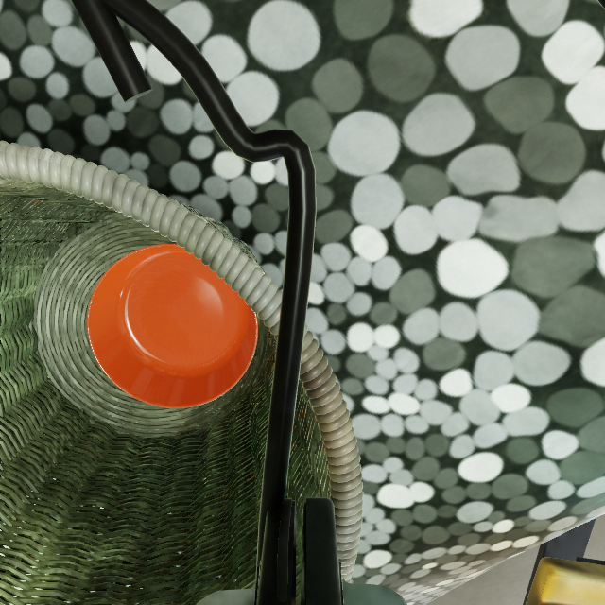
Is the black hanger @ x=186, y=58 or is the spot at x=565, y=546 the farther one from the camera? The spot at x=565, y=546
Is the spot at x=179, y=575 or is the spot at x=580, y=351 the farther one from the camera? The spot at x=580, y=351
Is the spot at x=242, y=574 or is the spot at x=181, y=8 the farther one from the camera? The spot at x=181, y=8
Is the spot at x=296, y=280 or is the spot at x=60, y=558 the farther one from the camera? The spot at x=60, y=558
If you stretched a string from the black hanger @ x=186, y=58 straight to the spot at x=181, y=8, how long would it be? 35.0 cm
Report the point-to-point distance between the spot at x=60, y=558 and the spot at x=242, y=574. 12.6 cm
